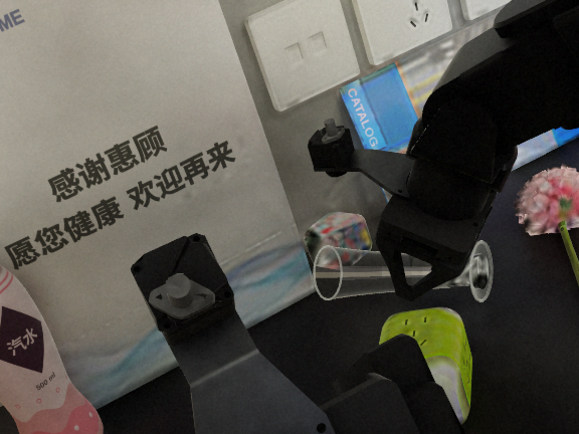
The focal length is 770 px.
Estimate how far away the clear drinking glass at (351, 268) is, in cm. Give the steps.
True span ~ 3.9 cm
Endpoints: (349, 249), (355, 295)
Span in pixels = sqrt((355 - 349)**2 + (295 - 249)**2) = 46 px
Depth = focal length * true span / span in pixels = 770 * 3.9 / 46 = 65.3 cm
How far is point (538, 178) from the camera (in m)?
0.641
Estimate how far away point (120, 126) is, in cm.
56.6
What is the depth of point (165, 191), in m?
0.605
